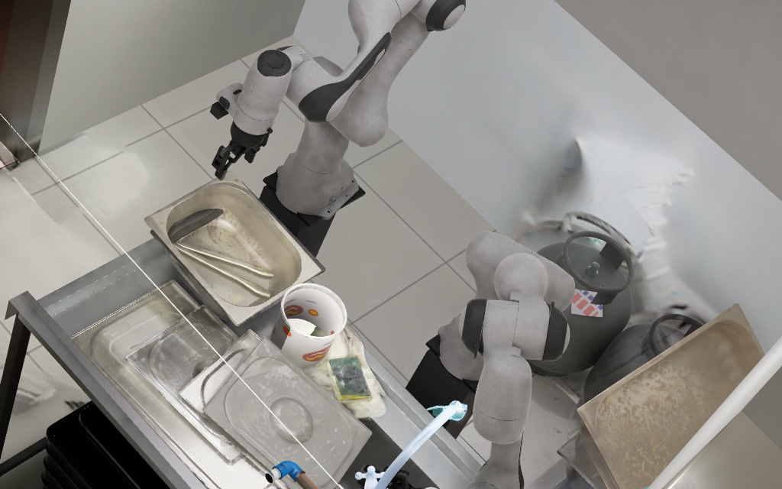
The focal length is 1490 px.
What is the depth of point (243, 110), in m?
3.071
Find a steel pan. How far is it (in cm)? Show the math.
Position in the image: (249, 228)
Edge pixels: (187, 194), (279, 298)
Size in the image = √((279 − 187)² + (298 − 194)²) = 139 px
Real size ≈ 32.3 cm
Distance = focal length × real size ÷ size in the image = 1490 × 32.3 ÷ 139 = 346.2 cm
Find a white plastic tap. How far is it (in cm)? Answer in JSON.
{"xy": [424, 434], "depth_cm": 269.6}
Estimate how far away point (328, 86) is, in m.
3.056
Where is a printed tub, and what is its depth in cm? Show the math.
Position in the image: (292, 328)
Edge pixels: (280, 305), (333, 340)
Size in the image = √((333 − 280)² + (340 − 305)²) = 64 px
Real size ≈ 14.3 cm
Distance = focal length × real size ÷ size in the image = 1490 × 14.3 ÷ 64 = 332.9 cm
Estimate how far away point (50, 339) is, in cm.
309.7
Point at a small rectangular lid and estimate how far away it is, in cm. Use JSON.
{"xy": [162, 367], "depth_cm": 316.8}
